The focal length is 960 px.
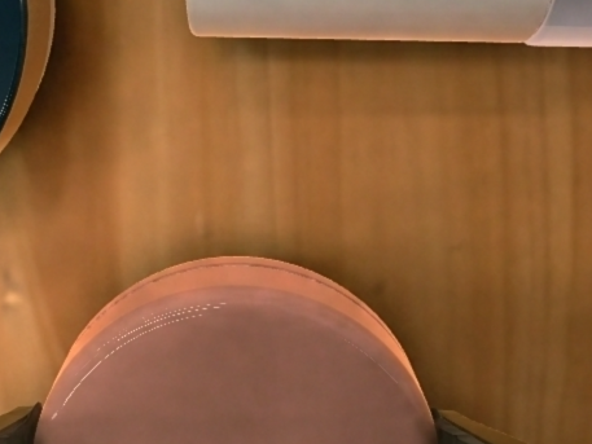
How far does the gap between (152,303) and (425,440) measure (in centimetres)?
4.0

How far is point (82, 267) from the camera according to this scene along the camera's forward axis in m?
0.154

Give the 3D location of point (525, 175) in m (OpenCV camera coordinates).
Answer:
(0.035, -0.007, 0.152)

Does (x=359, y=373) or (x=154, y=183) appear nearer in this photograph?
(x=359, y=373)

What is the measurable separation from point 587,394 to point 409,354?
1.19 inches

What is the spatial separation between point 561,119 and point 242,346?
0.206 feet

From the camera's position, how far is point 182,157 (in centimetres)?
14.9

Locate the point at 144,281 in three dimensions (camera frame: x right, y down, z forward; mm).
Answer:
(-21, 8, 134)

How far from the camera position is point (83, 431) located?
0.124 metres

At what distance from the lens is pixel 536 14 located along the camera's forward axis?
12.0 centimetres

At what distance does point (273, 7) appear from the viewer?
11.8 cm

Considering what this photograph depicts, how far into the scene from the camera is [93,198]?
15.1cm

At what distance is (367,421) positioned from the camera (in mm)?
126

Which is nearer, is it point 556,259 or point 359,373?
point 359,373

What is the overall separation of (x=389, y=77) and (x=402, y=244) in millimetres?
27

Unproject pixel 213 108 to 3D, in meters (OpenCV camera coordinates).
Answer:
(-0.013, -0.018, 0.148)

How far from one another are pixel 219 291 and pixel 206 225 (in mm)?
32

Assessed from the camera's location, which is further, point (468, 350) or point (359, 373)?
point (468, 350)

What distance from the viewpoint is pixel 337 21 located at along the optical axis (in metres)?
0.121

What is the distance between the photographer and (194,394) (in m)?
0.124

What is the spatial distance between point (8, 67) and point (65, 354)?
0.057 metres
